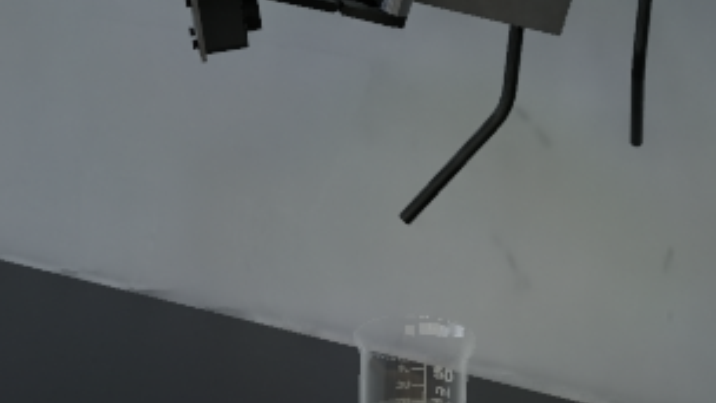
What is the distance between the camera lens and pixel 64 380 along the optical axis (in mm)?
1189

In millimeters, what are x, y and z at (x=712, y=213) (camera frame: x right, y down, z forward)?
(159, 5, 1133)

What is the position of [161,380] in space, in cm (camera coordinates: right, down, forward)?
(-9.2, 8.4, 119.0)

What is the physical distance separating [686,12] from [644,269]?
0.124 metres

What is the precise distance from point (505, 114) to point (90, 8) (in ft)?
1.226

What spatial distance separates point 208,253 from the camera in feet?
4.222

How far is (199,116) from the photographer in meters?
1.266

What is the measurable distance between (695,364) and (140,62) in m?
0.322

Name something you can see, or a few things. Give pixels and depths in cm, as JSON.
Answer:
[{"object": "clear glass beaker", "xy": [432, 361], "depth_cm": 106.2}]

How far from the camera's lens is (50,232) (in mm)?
1337

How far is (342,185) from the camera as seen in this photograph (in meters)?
1.233

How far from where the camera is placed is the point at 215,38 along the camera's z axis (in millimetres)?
930

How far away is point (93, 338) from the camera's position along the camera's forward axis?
123.9 centimetres

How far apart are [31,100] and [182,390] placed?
0.214 metres

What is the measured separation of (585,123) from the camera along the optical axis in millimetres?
1154
